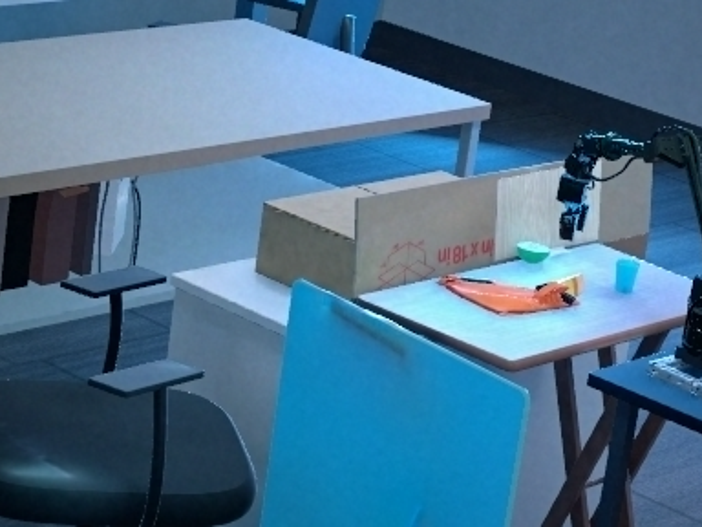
Question: Does the blue cup near (624,277) or the spot at (21,341) sit farther from the camera? Return JSON.
Answer: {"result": "spot at (21,341)"}

Question: please estimate depth for the orange bag near (499,293)
Report lengths in m. Return JSON.
Answer: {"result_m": 4.41}

Question: Depth to the spot at (403,271), please. Report lengths in m. Return JSON.
Answer: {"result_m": 4.42}

Question: Determine whether the spot at (556,430) is positioned farther from the camera than the spot at (432,332). Return JSON.
Answer: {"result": true}

Question: Can you measure the blue cup near (624,277) to the orange bag near (499,293) (m)? Return JSON.
Answer: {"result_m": 0.25}

